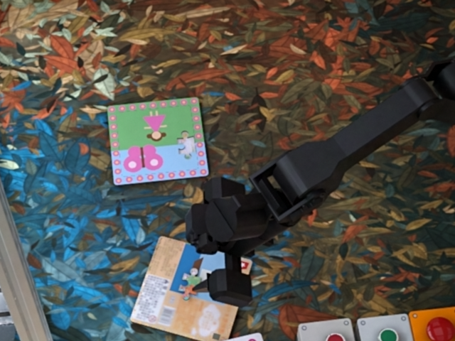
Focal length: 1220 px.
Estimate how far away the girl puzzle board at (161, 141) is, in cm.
194.9
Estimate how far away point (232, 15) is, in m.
2.05
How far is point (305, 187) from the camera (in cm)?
155.7
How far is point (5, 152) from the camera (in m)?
1.93
